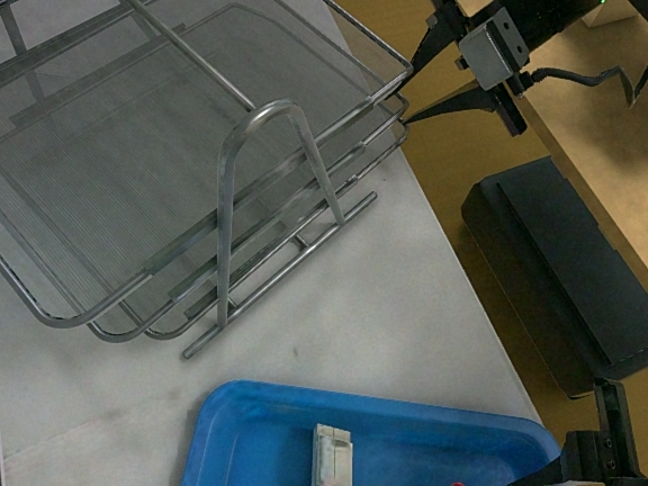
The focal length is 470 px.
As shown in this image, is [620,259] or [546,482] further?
[620,259]

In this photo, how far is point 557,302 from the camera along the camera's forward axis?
0.980 meters

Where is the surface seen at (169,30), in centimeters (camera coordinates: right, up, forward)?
(-8.7, 12.0, 27.4)

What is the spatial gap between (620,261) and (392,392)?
2.686 ft

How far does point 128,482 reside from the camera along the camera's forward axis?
408 mm

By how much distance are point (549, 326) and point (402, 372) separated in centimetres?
69.2

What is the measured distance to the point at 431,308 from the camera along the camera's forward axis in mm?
478

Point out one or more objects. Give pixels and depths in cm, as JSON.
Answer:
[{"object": "white circuit breaker", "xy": [325, 451], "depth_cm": 36.6}, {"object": "grey wire rack", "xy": [219, 133], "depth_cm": 38.1}]

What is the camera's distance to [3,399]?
0.433 m

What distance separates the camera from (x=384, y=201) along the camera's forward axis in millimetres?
530

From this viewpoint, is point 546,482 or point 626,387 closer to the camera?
point 546,482

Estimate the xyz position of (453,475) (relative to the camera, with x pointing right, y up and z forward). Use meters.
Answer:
(0.115, -0.205, 0.411)

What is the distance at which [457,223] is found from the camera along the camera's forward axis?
1333mm

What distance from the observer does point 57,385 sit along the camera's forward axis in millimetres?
439

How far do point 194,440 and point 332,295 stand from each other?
0.180 meters

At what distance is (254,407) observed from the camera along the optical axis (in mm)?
419

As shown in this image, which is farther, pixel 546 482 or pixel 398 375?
pixel 398 375

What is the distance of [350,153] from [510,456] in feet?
1.001
